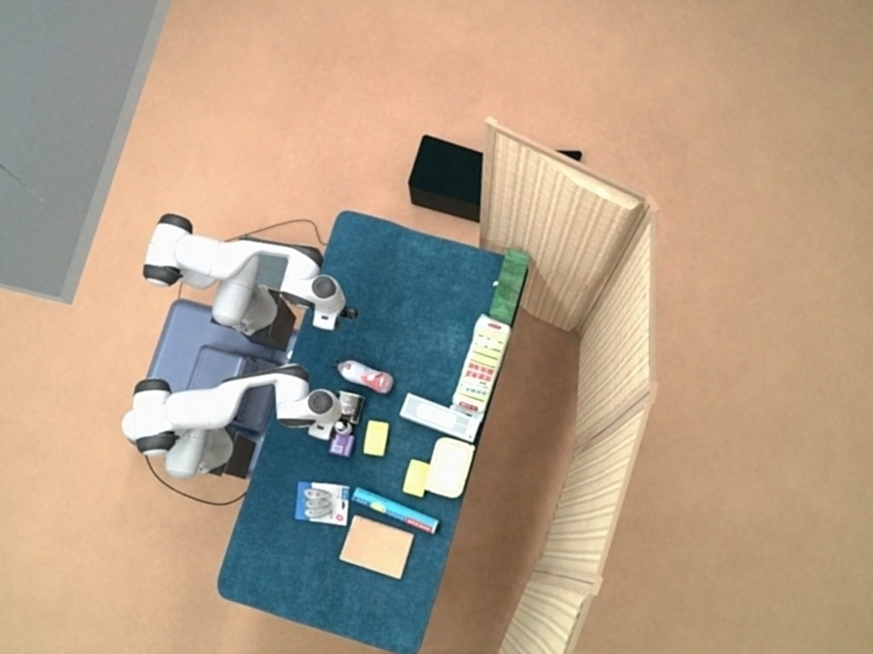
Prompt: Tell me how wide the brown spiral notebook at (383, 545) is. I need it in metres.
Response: 0.21

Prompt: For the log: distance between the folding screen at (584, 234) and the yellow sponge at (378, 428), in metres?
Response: 1.00

